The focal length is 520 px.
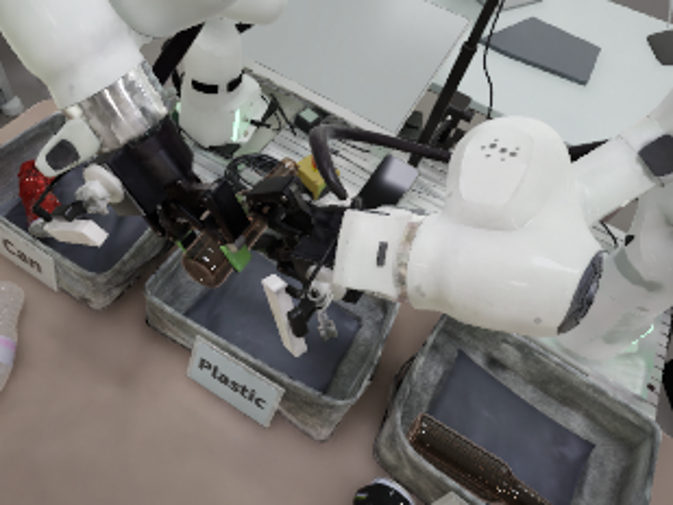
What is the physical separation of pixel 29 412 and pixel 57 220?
0.32 meters

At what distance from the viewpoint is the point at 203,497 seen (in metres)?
0.61

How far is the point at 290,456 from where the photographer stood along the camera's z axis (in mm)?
656

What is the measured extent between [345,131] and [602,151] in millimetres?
252

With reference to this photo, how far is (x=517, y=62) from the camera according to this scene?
138.2cm

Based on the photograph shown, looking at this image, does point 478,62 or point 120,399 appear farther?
point 478,62

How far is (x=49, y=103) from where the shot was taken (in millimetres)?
887

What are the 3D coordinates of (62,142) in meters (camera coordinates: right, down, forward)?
(-0.239, -0.095, 0.426)

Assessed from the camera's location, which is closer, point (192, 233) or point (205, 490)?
point (192, 233)

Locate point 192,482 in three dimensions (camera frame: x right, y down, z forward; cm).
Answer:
(-17.0, 26.8, 61.6)

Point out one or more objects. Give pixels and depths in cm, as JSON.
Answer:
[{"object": "can sign", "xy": [33, 260], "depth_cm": 67.5}, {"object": "grey slab", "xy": [547, 55], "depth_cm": 139.5}]

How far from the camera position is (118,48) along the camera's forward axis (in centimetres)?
41.0

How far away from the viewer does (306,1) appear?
3.989 ft

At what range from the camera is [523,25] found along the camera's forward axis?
4.793 feet

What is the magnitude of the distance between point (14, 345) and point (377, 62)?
91.6cm

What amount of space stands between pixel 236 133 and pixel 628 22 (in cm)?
124.1

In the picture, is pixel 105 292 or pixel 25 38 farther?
pixel 105 292

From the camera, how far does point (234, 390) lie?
0.65 metres
